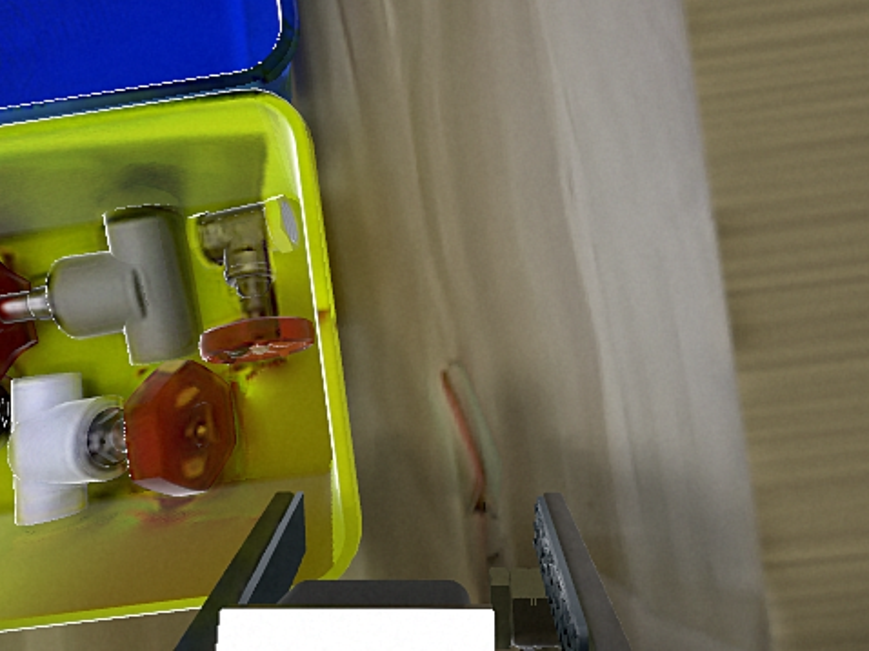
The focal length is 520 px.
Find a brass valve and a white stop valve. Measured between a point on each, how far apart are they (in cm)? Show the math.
Brass valve: at (251, 275), depth ≈ 23.5 cm
White stop valve: at (48, 468), depth ≈ 22.4 cm
Gap across the image ≈ 11.9 cm
Depth gap = 23.5 − 22.4 = 1.1 cm
Distance = √(gap across the image² + depth gap²) = √(11.9² + 1.1²) = 12.0 cm
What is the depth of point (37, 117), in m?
0.191
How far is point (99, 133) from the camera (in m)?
0.195
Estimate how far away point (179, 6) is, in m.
0.270
